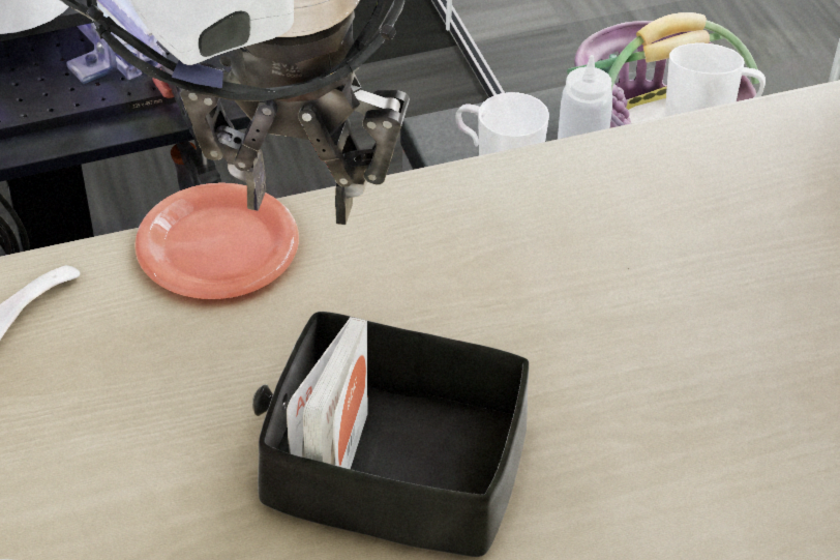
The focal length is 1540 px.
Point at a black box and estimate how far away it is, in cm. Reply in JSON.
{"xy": [461, 461], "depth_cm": 110.3}
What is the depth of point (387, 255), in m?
1.265
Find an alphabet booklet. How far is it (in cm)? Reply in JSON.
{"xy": [341, 377], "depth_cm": 103.5}
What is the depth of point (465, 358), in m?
1.115
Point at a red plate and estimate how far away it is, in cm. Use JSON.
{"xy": [244, 246], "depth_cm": 127.2}
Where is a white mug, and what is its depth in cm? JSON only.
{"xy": [502, 124], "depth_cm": 165.3}
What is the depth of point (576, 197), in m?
1.308
